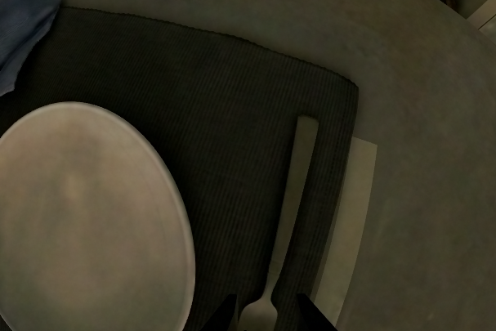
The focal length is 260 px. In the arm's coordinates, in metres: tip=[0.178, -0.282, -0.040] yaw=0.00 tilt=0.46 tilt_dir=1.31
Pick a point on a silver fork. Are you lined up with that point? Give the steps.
Silver fork: at (265, 311)
Spot straight below the gripper: (256, 278)
Gap right in the image: about 0.005 m
Gap up in the image: about -0.024 m
Image right, in the arm's axes = (cos(yaw), sin(yaw)) = (cos(0.00), sin(0.00)) = (1.000, 0.000)
Image up, in the arm's axes = (-sin(yaw), cos(yaw)) = (0.000, 1.000)
Move = gap right * image right + gap up * image up = 0.005 * (1.000, 0.000) + (-0.024) * (0.000, 1.000) = (0.005, -0.024) m
Goal = tip + move = (0.178, -0.282) + (0.005, -0.024) = (0.183, -0.306) m
Distance to move = sqrt(0.005^2 + (-0.024)^2) = 0.025 m
Lined up (within 0.02 m)? 0.025 >= 0.02, so no
